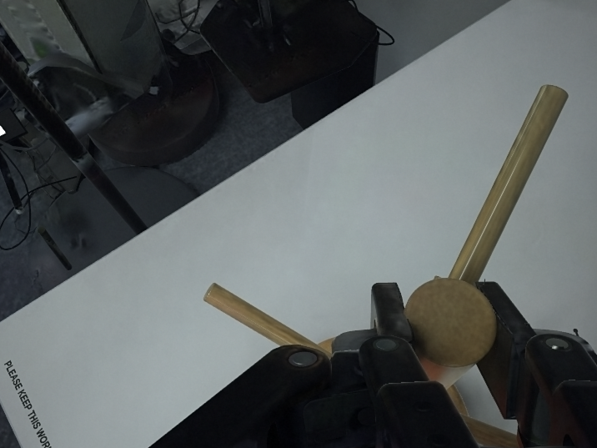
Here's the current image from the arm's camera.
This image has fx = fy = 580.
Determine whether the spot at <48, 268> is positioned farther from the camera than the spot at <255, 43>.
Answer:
Yes
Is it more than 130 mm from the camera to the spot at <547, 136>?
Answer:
Yes
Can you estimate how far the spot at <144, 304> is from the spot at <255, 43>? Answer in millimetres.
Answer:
Approx. 668 mm
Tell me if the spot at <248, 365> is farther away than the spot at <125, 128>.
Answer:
No
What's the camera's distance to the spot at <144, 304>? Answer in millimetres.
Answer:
Approx. 546 mm
